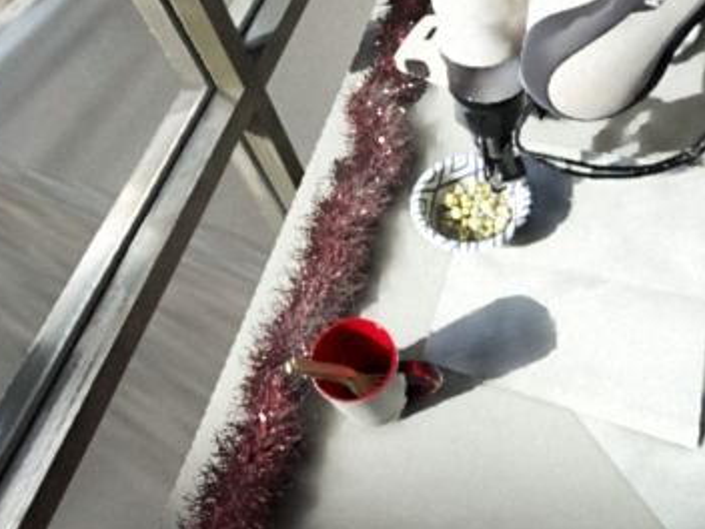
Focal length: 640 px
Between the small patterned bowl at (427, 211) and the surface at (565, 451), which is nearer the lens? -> The surface at (565, 451).
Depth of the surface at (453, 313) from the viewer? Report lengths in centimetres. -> 74.3 cm.
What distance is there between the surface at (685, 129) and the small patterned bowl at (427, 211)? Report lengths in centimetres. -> 35.3 cm.
